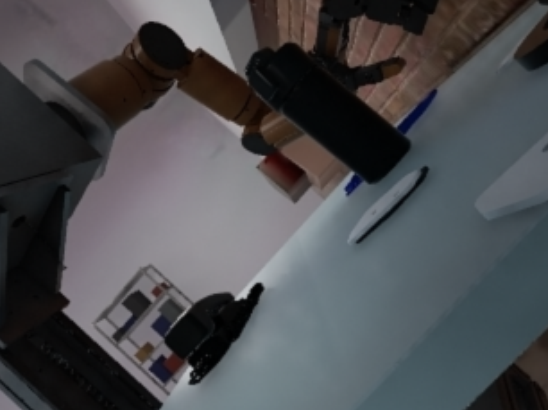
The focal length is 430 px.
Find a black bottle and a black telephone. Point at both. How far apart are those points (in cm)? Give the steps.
Black bottle: pixel (382, 151), depth ≈ 49.5 cm
Black telephone: pixel (183, 341), depth ≈ 48.0 cm
Gap across the image ≈ 30.9 cm
Depth gap = 49.5 - 48.0 = 1.5 cm
Total distance = √(gap across the image² + depth gap²) = √(30.9² + 1.5²) = 30.9 cm
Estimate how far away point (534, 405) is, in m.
0.68
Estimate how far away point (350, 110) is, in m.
0.49
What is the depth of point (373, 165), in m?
0.50
